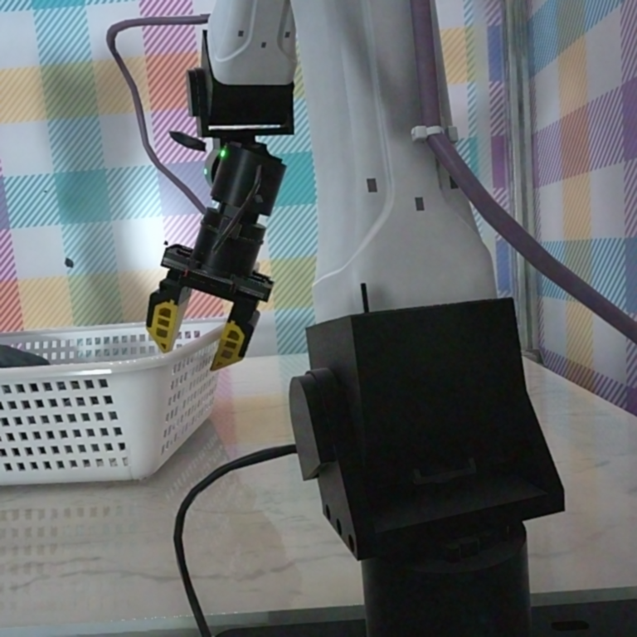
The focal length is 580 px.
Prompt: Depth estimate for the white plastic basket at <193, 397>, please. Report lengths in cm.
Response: 55.2

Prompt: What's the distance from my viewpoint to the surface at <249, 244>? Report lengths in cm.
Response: 50.7

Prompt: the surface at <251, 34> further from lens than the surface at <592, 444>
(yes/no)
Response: No

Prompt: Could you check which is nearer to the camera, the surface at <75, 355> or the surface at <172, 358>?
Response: surface at <172, 358>

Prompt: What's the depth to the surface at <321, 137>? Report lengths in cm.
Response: 23.7

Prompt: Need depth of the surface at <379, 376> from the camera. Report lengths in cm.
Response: 20.0

